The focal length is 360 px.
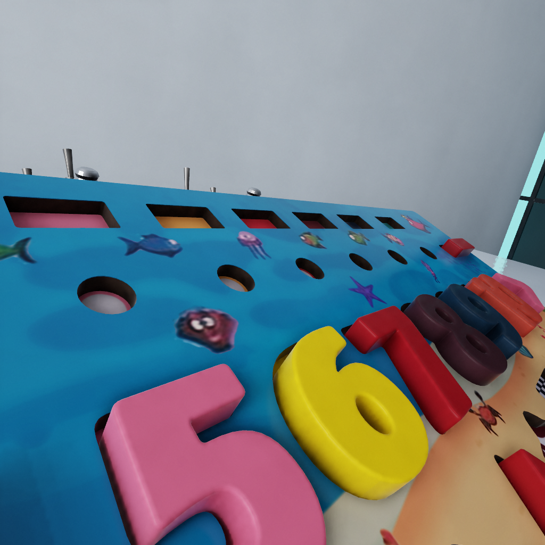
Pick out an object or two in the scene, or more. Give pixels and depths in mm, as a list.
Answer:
- purple number (462, 349): 122 mm

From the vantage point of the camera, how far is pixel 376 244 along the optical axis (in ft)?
0.623

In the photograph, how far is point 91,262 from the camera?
0.086 m

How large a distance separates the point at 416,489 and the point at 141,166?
38.7 cm

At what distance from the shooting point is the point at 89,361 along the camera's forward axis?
6.6 cm

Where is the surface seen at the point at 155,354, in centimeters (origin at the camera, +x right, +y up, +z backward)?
(-2.4, -1.7, -7.3)

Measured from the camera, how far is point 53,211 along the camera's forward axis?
10.1 cm

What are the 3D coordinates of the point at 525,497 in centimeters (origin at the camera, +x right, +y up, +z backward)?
(6.3, -5.6, -8.9)

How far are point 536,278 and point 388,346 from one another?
0.578m

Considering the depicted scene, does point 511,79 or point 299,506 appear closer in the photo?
point 299,506

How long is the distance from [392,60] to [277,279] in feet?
2.019

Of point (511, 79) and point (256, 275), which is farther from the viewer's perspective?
point (511, 79)

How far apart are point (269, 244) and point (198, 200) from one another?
0.032 metres

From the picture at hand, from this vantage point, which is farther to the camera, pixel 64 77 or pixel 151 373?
pixel 64 77

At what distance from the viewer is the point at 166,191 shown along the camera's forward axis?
131mm

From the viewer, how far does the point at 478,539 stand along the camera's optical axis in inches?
2.88

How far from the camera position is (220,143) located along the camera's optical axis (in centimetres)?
43.5

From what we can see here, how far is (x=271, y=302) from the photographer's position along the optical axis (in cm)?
10.6
